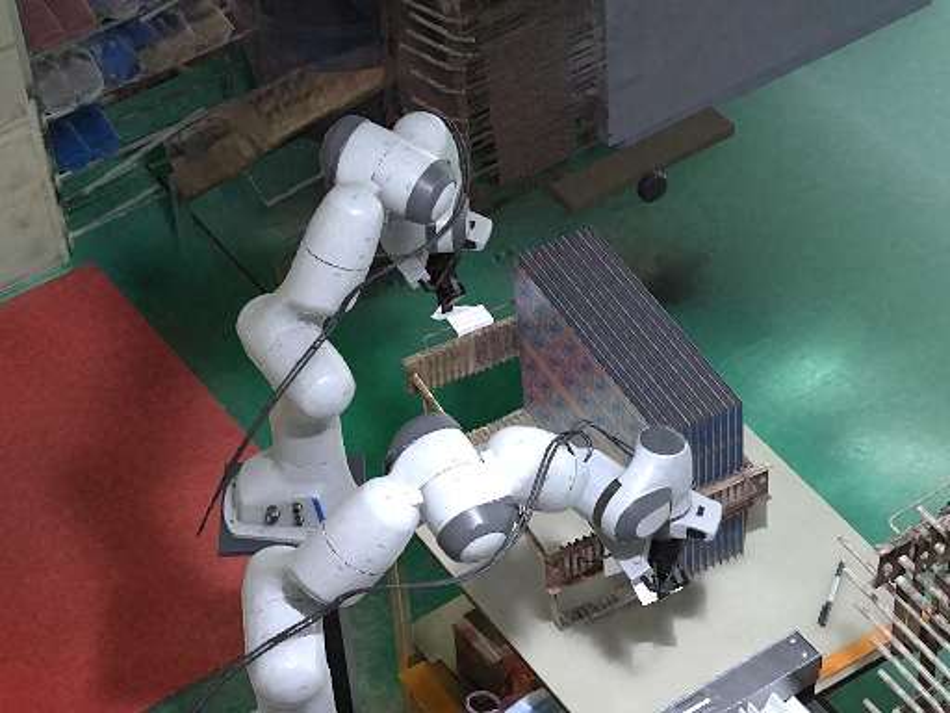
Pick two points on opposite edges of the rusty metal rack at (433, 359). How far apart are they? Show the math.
True span: about 22.6 cm
Opposite edges: (407, 395), (510, 315)
Span in the image = sqrt((510 - 407)^2 + (395 - 315)^2) = 130 px
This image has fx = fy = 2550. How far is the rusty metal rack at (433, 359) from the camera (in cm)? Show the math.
Depth = focal length * true span / span in the image = 2550 * 22.6 / 130 = 443.3 cm
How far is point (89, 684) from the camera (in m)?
5.217
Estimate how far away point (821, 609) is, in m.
4.217
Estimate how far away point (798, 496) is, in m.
4.400
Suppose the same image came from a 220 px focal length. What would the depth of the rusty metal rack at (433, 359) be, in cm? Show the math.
Depth = focal length * true span / span in the image = 220 * 22.6 / 130 = 38.2 cm
